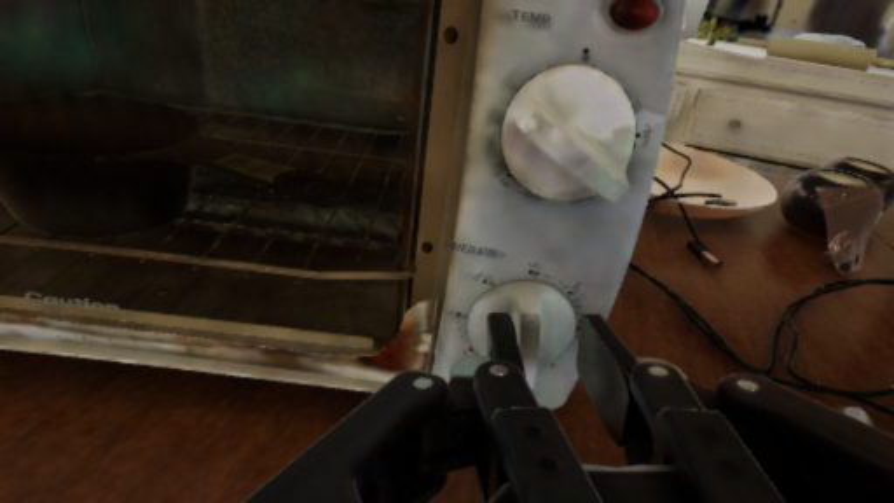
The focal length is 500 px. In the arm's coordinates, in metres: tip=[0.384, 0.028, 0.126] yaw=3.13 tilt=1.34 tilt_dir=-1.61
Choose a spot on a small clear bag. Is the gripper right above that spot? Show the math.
Small clear bag: at (845, 245)
Where the gripper would land: (504, 486)
Gap right in the picture ≈ 0.304 m
Gap up in the picture ≈ 0.231 m
Picture right, in the arm's axes = (cos(yaw), sin(yaw)) = (cos(3.13), sin(3.13)) = (-1.000, 0.012)
Picture up, in the arm's axes = (-sin(yaw), cos(yaw)) = (-0.012, -1.000)
Move = gap right × picture right + gap up × picture up = 0.304 × (-1.000, 0.012) + 0.231 × (-0.012, -1.000) = (-0.307, -0.227) m
Target = tip + move = (0.384, 0.028) + (-0.307, -0.227) = (0.077, -0.199) m
Distance to move = √((-0.307)² + (-0.227)²) = 0.382 m
Lined up (within 0.02 m)? 0.382 ≥ 0.02, so no
